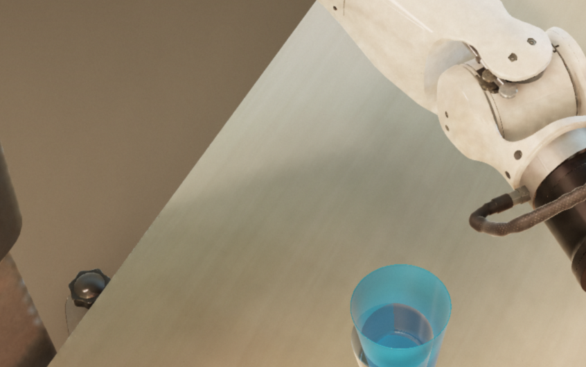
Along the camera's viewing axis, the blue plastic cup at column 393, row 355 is 36 inches out.
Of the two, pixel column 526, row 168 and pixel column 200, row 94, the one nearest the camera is pixel column 526, row 168.
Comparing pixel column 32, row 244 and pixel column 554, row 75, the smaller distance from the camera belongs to pixel column 554, row 75.
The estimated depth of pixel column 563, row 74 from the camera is 34 inches.
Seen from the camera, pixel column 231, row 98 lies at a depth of 87 inches.
